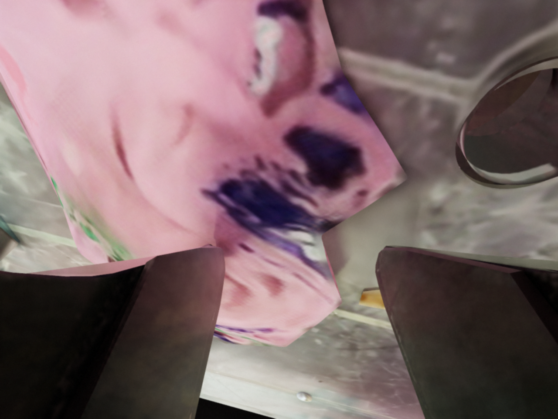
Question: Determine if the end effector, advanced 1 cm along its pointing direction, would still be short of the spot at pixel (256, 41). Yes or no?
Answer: yes

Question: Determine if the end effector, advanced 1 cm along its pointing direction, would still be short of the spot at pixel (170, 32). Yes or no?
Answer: yes

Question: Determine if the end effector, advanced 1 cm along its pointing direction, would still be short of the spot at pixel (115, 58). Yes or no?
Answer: yes

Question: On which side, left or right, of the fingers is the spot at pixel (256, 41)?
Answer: For the spot at pixel (256, 41), it's left.

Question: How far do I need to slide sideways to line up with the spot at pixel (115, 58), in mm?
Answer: 53 mm to the left, approximately.

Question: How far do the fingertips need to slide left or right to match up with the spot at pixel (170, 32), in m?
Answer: Best guess: 0.037 m to the left.

